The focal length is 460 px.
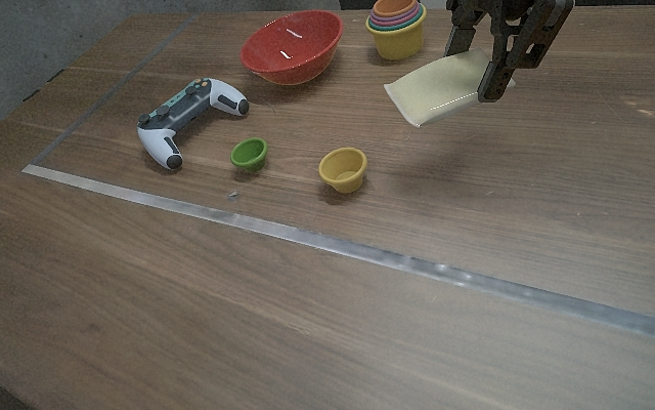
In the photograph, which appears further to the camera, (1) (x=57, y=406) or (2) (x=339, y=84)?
(2) (x=339, y=84)

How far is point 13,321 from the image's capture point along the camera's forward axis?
21.41 inches

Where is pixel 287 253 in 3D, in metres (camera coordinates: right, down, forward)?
(-0.043, 0.052, 0.498)

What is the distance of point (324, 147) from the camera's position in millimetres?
597

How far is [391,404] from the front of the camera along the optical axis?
0.368 m

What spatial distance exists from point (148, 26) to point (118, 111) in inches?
12.78

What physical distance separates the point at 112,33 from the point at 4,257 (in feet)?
2.113

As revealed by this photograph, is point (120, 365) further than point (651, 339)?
Yes

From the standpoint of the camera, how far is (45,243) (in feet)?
2.048

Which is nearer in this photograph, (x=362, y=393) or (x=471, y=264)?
(x=362, y=393)

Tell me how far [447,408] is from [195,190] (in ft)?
1.338

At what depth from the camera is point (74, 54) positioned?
3.362 feet

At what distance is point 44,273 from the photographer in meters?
0.585

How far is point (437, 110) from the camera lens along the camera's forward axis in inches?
16.72

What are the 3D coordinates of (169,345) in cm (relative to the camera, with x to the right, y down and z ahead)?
(-15.7, 14.0, 46.2)

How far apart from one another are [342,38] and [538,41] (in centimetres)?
45.3

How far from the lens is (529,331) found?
37.6cm
